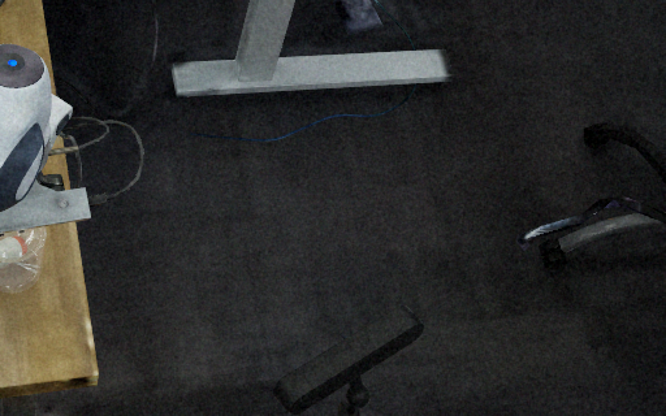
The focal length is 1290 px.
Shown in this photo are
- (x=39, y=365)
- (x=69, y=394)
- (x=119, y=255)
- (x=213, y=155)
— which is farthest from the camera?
(x=213, y=155)

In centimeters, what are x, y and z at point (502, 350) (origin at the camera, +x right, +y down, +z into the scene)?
(35.9, 30.2, 273.1)

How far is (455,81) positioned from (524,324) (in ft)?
2.107

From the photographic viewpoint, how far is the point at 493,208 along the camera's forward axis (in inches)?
114.67

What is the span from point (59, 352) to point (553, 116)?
1674 millimetres

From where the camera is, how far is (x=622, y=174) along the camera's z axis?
3039 mm

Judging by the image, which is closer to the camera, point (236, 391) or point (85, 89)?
point (236, 391)

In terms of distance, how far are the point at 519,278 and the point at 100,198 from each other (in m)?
1.476

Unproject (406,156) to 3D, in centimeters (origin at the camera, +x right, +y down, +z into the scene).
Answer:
(16.7, -11.7, 293.6)

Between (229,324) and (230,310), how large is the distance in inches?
1.29

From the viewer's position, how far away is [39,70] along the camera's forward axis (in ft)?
4.569

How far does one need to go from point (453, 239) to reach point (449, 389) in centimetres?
35.9

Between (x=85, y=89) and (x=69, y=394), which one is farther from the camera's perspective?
(x=85, y=89)

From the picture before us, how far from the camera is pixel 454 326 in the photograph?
107.71 inches

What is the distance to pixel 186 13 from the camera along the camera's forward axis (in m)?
3.013

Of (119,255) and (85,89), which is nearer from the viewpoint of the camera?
(119,255)

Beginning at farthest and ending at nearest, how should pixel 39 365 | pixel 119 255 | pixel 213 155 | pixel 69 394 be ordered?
pixel 213 155
pixel 119 255
pixel 69 394
pixel 39 365

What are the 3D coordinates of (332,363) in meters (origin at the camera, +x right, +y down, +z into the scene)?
(-0.001, 0.155, 1.289)

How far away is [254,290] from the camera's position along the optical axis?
268.1 cm

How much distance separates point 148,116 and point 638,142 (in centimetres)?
109.9

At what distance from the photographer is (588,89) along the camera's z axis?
315.3 centimetres

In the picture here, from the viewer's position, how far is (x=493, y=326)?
9.041ft

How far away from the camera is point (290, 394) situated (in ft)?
4.152
